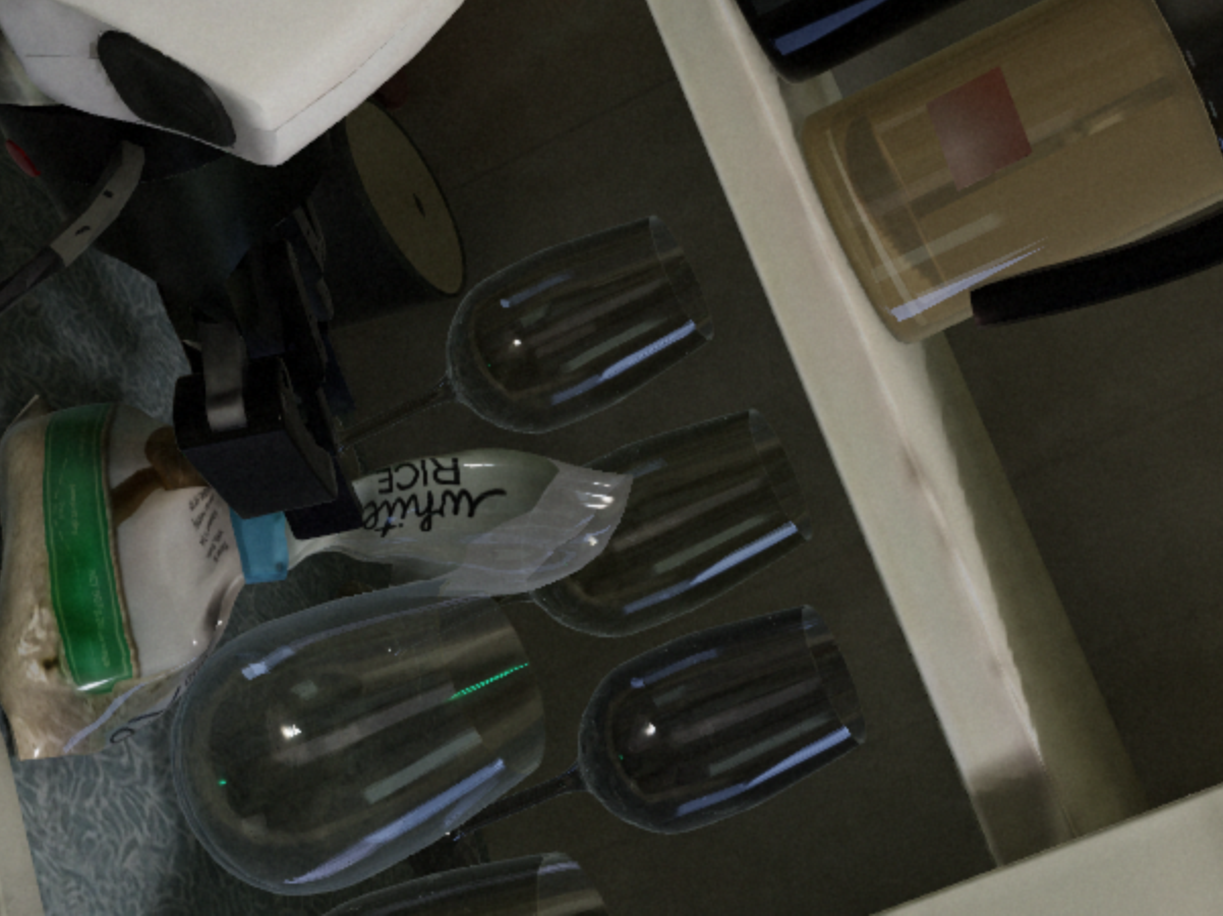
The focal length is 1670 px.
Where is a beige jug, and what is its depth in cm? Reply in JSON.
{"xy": [1051, 200], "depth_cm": 44.7}
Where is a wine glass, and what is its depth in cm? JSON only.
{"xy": [397, 731], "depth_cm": 52.7}
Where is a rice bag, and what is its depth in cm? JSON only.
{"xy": [72, 493], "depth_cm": 52.4}
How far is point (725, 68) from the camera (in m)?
0.446
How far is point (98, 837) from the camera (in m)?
0.521
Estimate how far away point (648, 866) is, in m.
0.739
